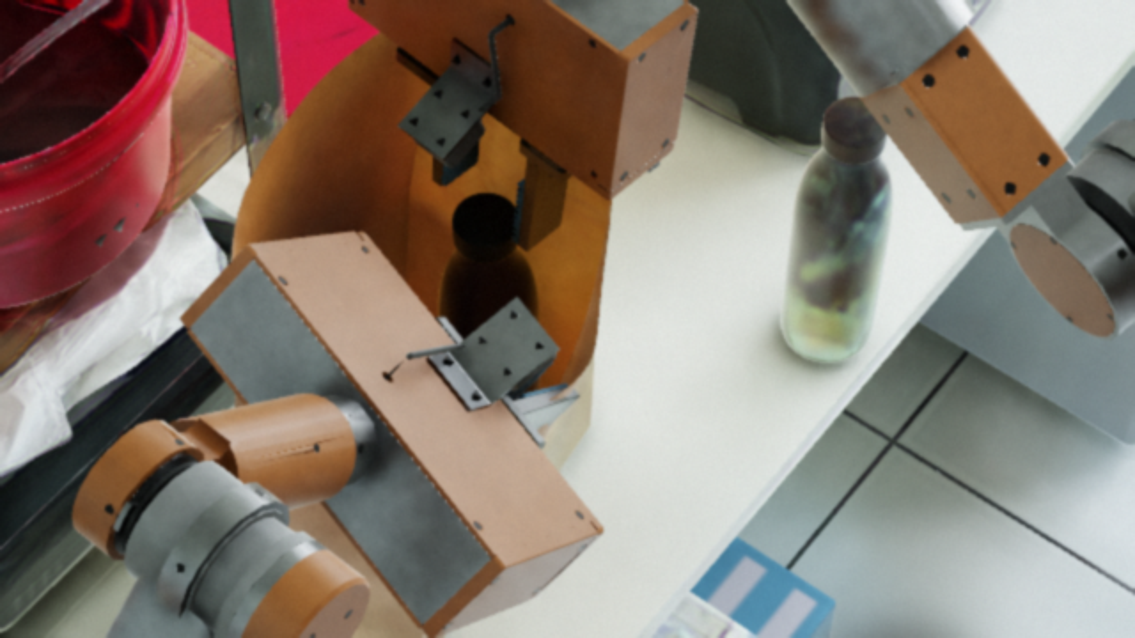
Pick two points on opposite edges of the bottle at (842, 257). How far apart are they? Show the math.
Physical span ≈ 4.9 cm
Edges: (787, 250), (884, 263)
Span in pixels = sqrt((884 - 787)^2 + (263 - 250)^2) = 98 px
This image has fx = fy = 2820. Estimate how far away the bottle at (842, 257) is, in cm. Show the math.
Depth = focal length * physical span / span in pixels = 2820 * 4.9 / 98 = 141.0 cm
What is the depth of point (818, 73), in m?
1.527
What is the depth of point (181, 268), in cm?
140.0
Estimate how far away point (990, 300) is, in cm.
238.9
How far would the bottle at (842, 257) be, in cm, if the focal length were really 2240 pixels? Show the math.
Depth = focal length * physical span / span in pixels = 2240 * 4.9 / 98 = 112.0 cm
